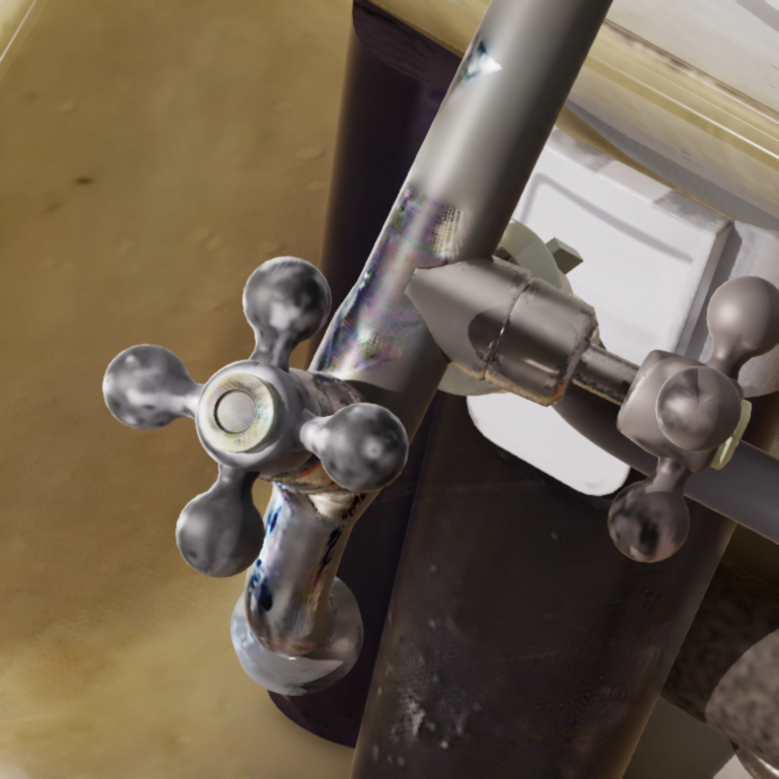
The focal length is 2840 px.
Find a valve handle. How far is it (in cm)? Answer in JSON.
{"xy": [709, 427], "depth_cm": 51.9}
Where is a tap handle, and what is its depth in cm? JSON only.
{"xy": [235, 408], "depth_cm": 50.5}
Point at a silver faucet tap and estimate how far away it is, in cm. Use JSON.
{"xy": [443, 246], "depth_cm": 54.4}
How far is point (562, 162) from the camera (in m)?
0.84
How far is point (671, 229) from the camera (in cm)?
82.6
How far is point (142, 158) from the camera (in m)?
0.96
